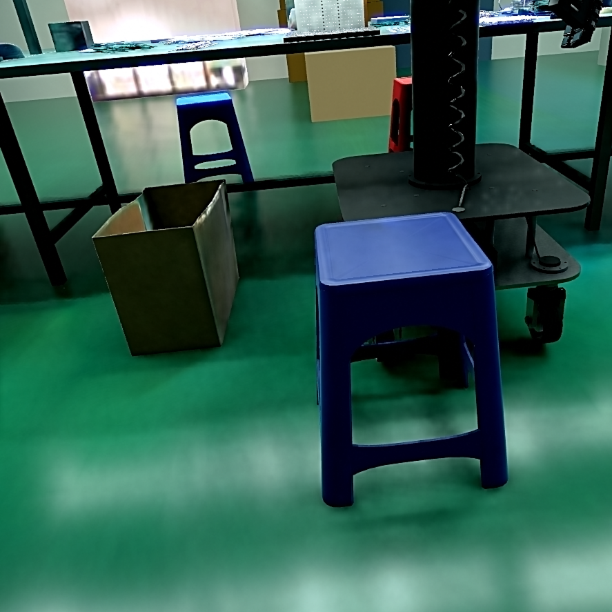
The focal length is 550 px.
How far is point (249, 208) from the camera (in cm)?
262.7
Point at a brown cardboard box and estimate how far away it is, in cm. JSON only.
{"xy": [190, 296], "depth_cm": 147.9}
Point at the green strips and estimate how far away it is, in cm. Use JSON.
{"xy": [122, 47], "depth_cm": 184.0}
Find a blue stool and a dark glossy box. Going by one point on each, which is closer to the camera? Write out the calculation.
Blue stool: pixel (397, 268), depth ≈ 90.2 cm
Dark glossy box: pixel (73, 32), depth ≈ 207.8 cm
Comparison: 90.2 < 207.8
Closer to the camera: blue stool
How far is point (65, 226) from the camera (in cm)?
209.2
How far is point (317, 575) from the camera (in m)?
0.916
